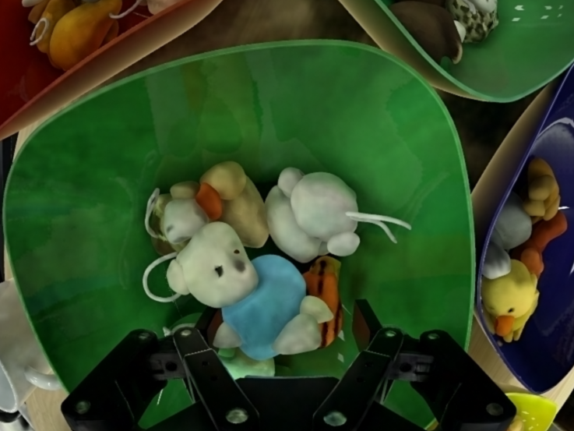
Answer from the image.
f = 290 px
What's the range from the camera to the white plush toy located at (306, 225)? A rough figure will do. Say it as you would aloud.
thirteen centimetres
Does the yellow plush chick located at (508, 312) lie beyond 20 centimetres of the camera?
nope
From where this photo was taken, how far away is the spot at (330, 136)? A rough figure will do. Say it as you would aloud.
fourteen centimetres
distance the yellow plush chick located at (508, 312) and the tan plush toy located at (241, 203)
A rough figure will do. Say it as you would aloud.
seventeen centimetres
